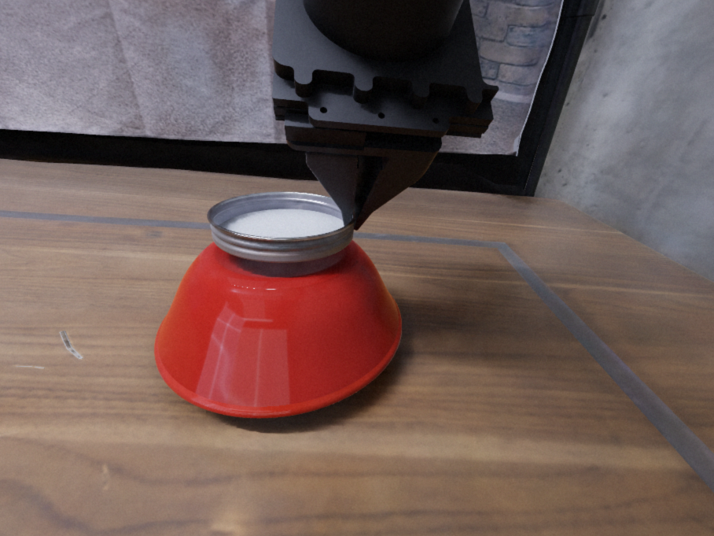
[request] What is the depth value of the silver jar lid at pixel (276, 235)?
[reply] 17.9 centimeters
[request] Does the spot at (579, 250) lie beyond 20 centimeters of the camera? Yes or no?
[reply] Yes
[request] Which is nearer to us in this shot, the spot at (255, 145) or the spot at (168, 358)?
[reply] The spot at (168, 358)
